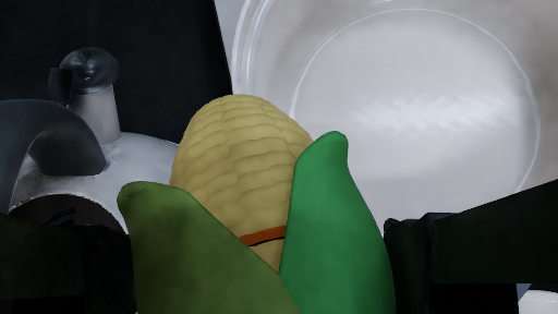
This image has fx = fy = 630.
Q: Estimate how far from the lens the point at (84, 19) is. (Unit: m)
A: 0.293 metres
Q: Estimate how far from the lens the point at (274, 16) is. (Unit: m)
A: 0.200 metres
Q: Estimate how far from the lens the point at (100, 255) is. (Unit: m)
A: 0.098 metres
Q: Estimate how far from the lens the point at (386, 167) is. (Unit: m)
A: 0.224 metres
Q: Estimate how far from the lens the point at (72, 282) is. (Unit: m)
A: 0.091 metres
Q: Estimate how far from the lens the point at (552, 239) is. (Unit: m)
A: 0.061 metres
